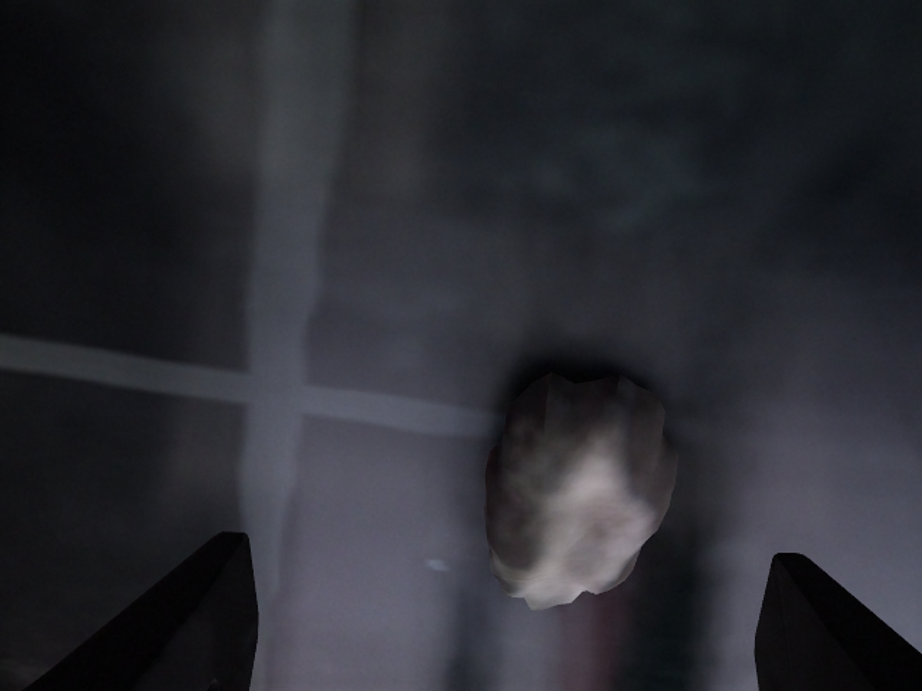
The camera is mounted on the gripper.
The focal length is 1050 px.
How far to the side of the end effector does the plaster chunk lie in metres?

0.007 m right.

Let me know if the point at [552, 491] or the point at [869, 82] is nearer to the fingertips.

The point at [552, 491].

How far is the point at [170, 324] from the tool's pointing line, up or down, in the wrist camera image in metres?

0.013 m up.

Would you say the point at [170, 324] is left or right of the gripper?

Left.

